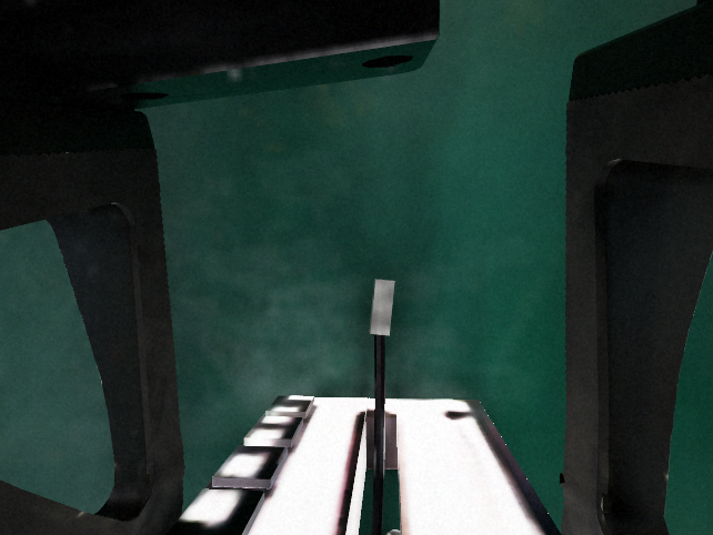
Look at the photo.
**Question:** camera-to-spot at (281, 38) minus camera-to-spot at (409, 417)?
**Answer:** -69 millimetres

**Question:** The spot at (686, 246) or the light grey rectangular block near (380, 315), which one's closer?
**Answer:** The spot at (686, 246)

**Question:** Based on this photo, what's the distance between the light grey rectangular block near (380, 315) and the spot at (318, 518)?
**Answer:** 53 millimetres

